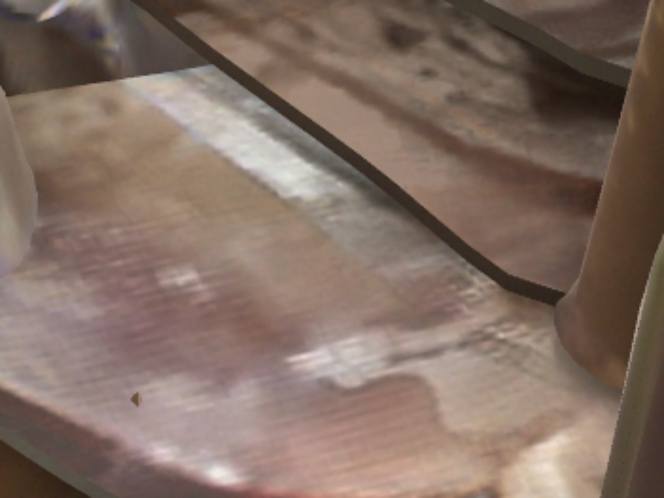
- i need the depth for pixel x=417, y=364
(A) 88.3 centimetres (B) 39.5 centimetres (C) 59.0 centimetres (D) 132.1 centimetres
- (B)
- Distance of pixel x=417, y=364 relative to pixel x=254, y=239?
(A) 2.0 centimetres (B) 0.7 centimetres (C) 1.1 centimetres (D) 3.6 centimetres
- (D)
- Is distance camera to pixel x=386, y=124 smaller than 20 centimetres?
(A) No (B) Yes
- (A)
- How far are pixel x=214, y=373 and pixel x=400, y=358 from each other?
(A) 1.8 centimetres (B) 2.8 centimetres
- (B)
- I'd like the distance from the camera to pixel x=254, y=239.
(A) 41.1 centimetres (B) 27.8 centimetres (C) 60.8 centimetres
- (A)
